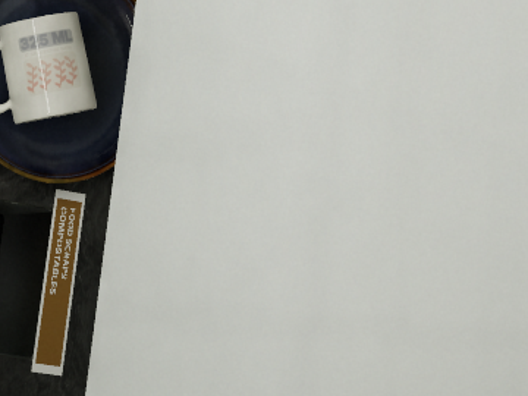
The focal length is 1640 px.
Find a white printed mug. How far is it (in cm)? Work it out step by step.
Pixel: (35, 59)
Opposite edges: (17, 22), (37, 119)
Span in the image = √((37 − 17)² + (119 − 22)²) = 99 px
Real span ≈ 9.5 cm
Depth = focal length × real span / span in the image = 1640 × 9.5 / 99 = 157.4 cm
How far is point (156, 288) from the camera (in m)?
1.067
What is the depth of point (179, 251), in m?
1.048
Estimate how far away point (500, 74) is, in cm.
78.3
